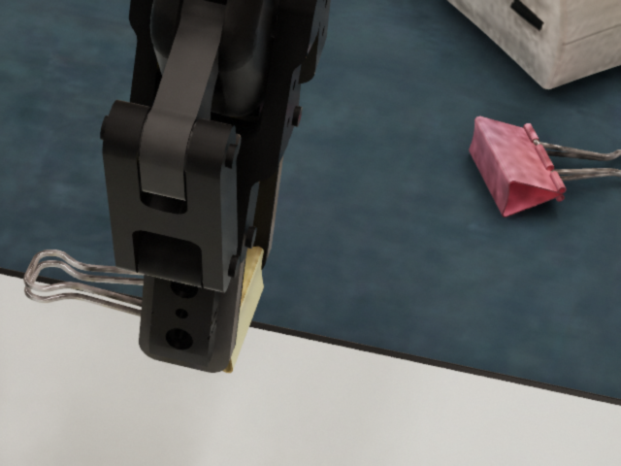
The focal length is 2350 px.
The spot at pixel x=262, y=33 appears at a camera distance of nineteen inches.
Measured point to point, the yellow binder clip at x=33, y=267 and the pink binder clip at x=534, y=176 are eight inches apart.
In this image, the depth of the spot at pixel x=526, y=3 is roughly thirty inches.
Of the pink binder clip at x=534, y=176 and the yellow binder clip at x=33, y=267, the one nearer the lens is the yellow binder clip.
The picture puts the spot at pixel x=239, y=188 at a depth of twenty inches.
